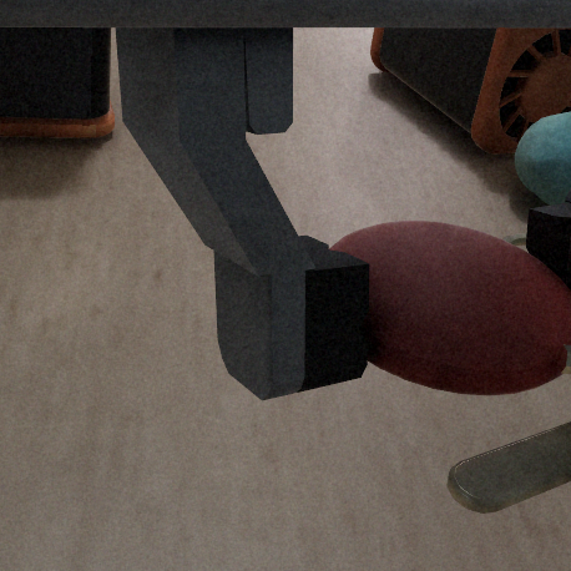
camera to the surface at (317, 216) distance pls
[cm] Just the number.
31.1
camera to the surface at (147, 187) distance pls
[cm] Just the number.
31.1
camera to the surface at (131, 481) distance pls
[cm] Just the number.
19.9
